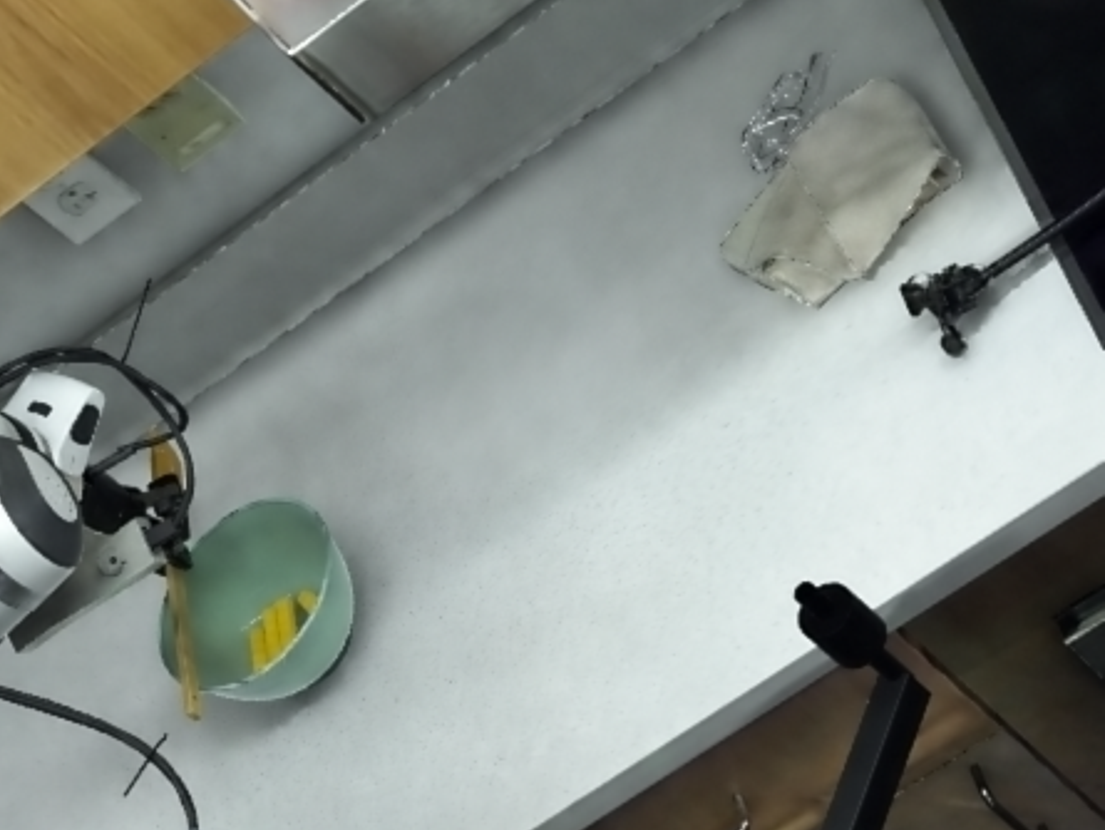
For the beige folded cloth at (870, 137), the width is 0.6 feet.
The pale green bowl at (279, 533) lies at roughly 9.4 feet from the camera.
